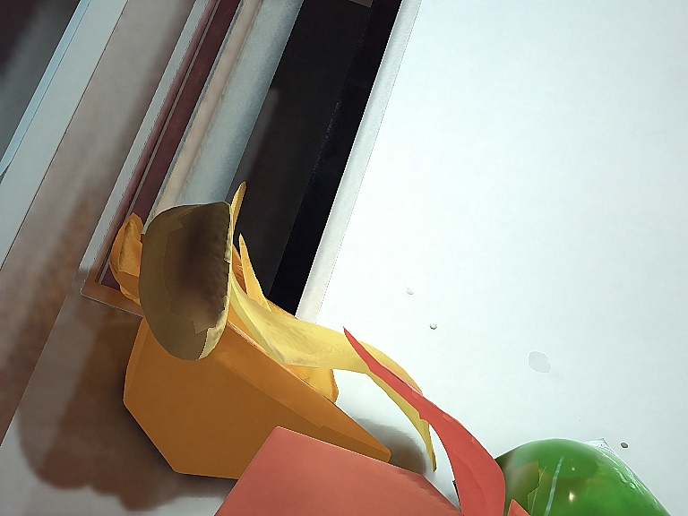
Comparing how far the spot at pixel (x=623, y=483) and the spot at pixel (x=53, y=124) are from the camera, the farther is the spot at pixel (x=623, y=483).
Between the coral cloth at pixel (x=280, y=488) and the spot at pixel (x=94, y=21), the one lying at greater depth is the coral cloth at pixel (x=280, y=488).
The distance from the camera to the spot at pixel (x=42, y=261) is 1.17 m.
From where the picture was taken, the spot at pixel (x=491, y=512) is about 1.32 m away.
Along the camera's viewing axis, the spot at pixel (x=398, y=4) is 1.74 m out.
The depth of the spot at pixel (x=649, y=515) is 1.37 m.
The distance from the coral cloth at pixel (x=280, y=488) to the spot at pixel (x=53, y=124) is 0.32 m.
